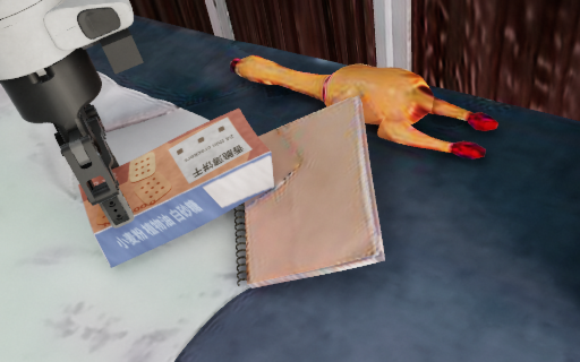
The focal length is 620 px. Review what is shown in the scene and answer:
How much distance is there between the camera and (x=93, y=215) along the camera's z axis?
0.596 metres

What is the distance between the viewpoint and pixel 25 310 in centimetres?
59.6

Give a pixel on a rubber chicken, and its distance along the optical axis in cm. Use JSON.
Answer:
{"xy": [406, 89], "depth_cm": 64.5}

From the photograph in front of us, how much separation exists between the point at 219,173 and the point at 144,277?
0.126m

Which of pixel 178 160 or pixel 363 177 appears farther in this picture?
pixel 178 160

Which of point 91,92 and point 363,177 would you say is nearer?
point 91,92

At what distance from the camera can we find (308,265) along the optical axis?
0.549 metres

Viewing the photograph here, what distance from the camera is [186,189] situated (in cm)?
58.9

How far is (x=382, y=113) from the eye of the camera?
2.154 feet

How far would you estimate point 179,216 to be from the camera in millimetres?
599

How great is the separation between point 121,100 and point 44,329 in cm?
32.6

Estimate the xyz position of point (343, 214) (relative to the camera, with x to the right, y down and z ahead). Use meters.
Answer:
(0.049, 0.031, 0.566)

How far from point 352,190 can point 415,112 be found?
13.3 centimetres

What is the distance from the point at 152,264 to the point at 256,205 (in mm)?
118

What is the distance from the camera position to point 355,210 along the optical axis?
0.563 m

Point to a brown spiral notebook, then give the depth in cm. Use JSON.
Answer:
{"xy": [290, 226], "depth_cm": 58.5}

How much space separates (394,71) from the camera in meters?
0.657

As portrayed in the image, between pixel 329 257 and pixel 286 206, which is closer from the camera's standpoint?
pixel 329 257

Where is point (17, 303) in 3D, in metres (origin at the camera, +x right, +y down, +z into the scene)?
(-0.267, 0.120, 0.603)
